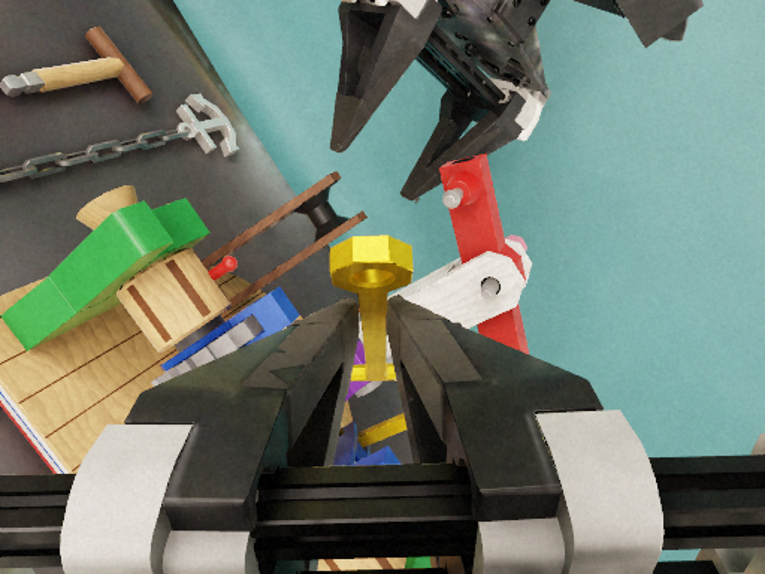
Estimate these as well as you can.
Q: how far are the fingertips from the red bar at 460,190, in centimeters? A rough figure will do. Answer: Roughly 13 centimeters.
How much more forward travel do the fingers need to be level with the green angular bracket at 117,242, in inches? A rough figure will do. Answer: Roughly 3 inches.
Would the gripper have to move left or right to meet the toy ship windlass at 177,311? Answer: Left.
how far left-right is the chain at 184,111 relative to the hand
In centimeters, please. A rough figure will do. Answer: Left 17 centimeters.
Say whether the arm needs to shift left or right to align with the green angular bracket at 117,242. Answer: Left.
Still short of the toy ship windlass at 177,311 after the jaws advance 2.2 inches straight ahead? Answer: Yes.
